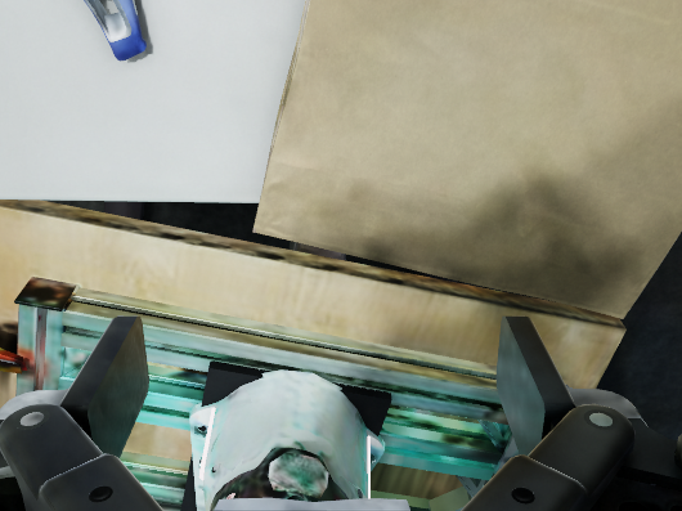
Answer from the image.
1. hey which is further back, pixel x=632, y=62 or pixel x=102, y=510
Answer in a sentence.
It would be pixel x=632, y=62.
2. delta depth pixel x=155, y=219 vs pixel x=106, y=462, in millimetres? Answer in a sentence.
Pixel x=155, y=219 is 1292 millimetres farther back.
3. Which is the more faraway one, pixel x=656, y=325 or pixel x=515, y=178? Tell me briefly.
Farther: pixel x=656, y=325
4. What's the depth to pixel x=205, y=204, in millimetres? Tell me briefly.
Looks like 1384 millimetres.
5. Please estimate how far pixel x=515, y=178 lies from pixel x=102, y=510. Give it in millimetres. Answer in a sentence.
My estimate is 347 millimetres.
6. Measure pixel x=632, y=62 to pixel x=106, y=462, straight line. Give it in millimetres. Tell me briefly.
Just about 362 millimetres.
